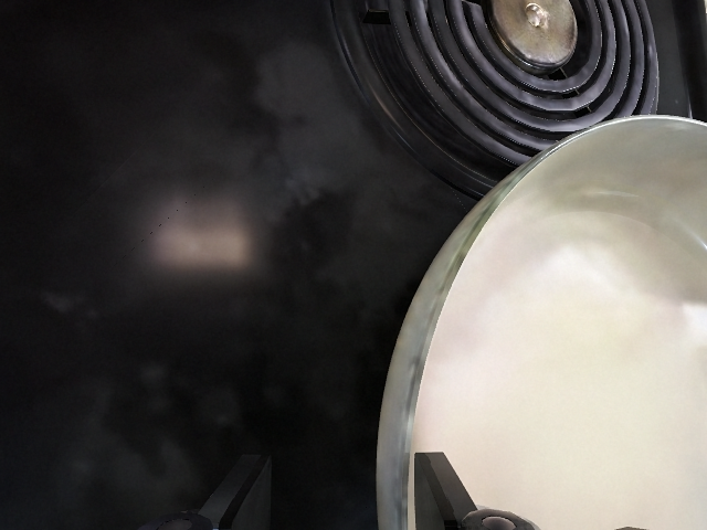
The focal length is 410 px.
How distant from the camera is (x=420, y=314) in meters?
0.13

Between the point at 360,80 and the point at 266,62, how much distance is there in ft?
0.15

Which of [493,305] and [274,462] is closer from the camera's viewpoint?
[274,462]

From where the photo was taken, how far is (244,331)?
0.560 feet

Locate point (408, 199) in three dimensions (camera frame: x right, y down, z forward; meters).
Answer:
(0.027, -0.032, 0.204)

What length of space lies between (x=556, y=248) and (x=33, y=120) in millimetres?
233

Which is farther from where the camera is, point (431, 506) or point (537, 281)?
point (537, 281)

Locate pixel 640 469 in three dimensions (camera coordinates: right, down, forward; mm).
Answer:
(142, 102, 205)

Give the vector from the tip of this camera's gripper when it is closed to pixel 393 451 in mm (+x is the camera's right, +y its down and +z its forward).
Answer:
(15, -5, 12)

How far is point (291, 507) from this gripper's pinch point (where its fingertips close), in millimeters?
73

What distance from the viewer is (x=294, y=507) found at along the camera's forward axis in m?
0.17

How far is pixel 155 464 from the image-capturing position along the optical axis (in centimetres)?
15.4

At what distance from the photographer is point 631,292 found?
0.721 feet

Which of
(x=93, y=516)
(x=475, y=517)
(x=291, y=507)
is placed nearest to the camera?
(x=475, y=517)

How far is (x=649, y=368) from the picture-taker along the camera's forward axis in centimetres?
21.6

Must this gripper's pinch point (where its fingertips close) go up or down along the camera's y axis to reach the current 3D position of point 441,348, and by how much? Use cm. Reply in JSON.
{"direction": "up", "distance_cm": 2.4}

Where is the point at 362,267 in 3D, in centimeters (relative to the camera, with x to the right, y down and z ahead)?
(0.4, 0.1, 19.2)

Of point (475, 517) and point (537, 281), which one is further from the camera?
point (537, 281)

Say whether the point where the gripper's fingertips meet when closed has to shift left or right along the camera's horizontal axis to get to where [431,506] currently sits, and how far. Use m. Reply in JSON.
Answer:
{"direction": "right", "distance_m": 0.019}

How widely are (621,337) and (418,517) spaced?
0.545ft

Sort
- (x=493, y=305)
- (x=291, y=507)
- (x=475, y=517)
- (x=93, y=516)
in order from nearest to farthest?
(x=475, y=517) < (x=93, y=516) < (x=291, y=507) < (x=493, y=305)

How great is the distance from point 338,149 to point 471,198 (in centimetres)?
7.4

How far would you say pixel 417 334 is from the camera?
0.13 metres

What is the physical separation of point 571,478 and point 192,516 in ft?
0.61

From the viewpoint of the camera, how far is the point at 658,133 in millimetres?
186

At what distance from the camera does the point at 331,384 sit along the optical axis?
180 mm

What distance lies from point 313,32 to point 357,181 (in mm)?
76
